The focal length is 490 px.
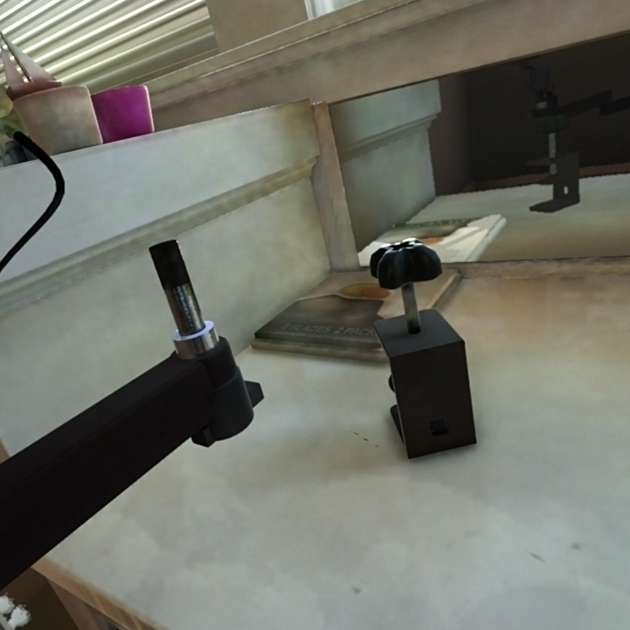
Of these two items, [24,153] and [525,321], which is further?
[24,153]

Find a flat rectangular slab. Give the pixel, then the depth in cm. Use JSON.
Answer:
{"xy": [282, 348], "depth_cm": 47.5}

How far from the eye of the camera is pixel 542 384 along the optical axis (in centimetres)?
34.0

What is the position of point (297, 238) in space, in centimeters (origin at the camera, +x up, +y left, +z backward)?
(9.0, 2.1, -58.2)

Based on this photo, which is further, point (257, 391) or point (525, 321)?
point (525, 321)

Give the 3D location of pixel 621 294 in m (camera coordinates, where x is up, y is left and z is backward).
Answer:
(0.017, -0.268, -0.433)

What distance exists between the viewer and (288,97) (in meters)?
0.572

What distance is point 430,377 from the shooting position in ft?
0.917

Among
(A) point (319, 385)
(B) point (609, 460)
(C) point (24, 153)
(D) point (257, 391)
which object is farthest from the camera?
(C) point (24, 153)

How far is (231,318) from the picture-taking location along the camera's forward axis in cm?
49.1

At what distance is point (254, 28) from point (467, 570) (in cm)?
56.3

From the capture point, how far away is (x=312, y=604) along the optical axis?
22.6 centimetres

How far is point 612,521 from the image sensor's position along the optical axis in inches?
9.09

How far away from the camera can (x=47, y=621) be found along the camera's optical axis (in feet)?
1.823

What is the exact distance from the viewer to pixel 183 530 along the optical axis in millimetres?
288

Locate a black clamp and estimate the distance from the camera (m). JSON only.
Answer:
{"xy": [427, 420], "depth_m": 0.290}

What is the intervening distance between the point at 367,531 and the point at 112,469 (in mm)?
150

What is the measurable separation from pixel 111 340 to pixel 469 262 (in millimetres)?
377
